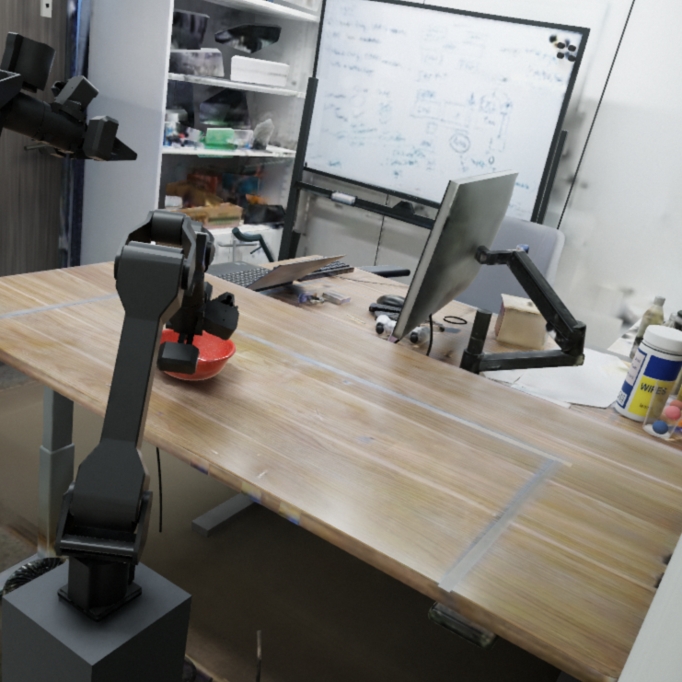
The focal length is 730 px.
Can you tell me which is farther away, the white wipes canister seen at x=654, y=347 or the spot at x=678, y=481?
the white wipes canister seen at x=654, y=347
Can you tell me which is farther away, the spot at x=407, y=358 or the spot at x=297, y=633?
the spot at x=297, y=633
Can you tell me which is farther away, the clear cup seen at x=674, y=400 or the spot at x=318, y=640?
the spot at x=318, y=640
